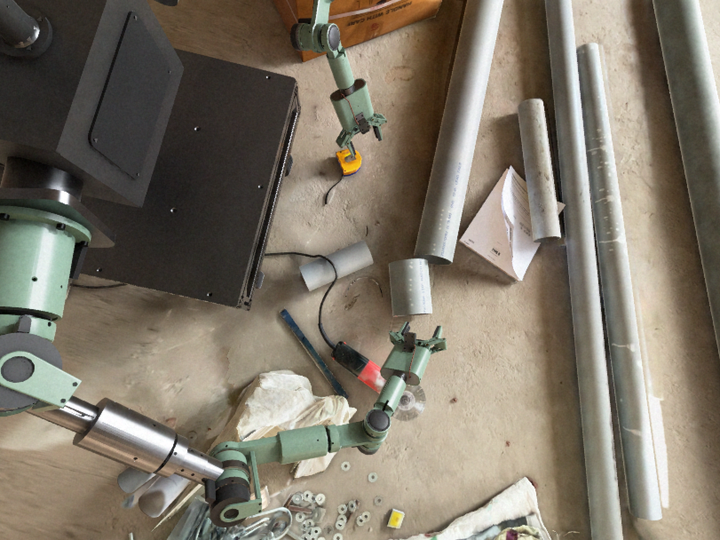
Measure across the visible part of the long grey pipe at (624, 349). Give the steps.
Real span ≈ 143.6 cm
Opposite edges: (586, 42), (646, 519)
Apparent span = √((646 - 586)² + (519 - 42)²) = 481 px
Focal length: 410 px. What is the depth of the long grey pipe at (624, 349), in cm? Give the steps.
Depth = focal length × real span / apparent span = 410 × 143.6 / 481 = 122.4 cm
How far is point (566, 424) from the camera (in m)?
1.239
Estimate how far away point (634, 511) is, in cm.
117.2
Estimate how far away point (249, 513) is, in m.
0.696
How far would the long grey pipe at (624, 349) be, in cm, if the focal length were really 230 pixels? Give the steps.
Depth = focal length × real span / apparent span = 230 × 143.6 / 481 = 68.7 cm
